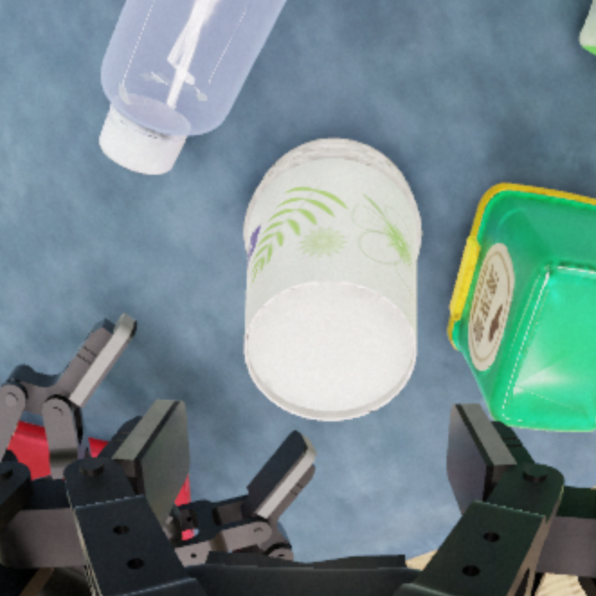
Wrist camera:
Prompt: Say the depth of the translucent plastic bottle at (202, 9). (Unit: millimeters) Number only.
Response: 169

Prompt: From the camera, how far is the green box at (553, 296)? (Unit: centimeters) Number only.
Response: 19.7

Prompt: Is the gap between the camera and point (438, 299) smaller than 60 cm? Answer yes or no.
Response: yes

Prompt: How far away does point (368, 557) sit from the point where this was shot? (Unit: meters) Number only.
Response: 0.085

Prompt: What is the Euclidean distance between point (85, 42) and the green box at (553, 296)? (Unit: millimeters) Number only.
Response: 216

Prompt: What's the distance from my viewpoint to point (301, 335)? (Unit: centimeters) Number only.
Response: 17.8

